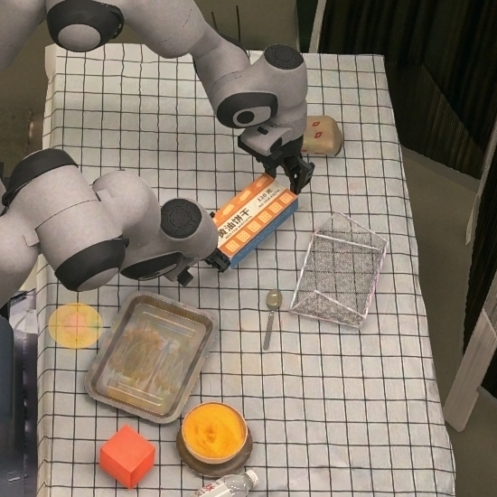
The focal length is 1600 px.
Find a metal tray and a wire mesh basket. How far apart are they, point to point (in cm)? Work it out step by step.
Metal tray: pixel (141, 334), depth ≈ 294.7 cm
Wire mesh basket: pixel (334, 321), depth ≈ 300.6 cm
Difference across the image ≈ 36.0 cm
Depth difference = 300.6 - 294.7 = 5.9 cm
Total distance = sqrt(difference across the image^2 + depth difference^2) = sqrt(36.0^2 + 5.9^2) = 36.5 cm
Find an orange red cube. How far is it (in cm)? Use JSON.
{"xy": [131, 456], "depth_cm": 273.2}
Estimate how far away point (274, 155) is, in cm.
290.4
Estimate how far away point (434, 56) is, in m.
3.597
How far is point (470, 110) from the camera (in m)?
3.696
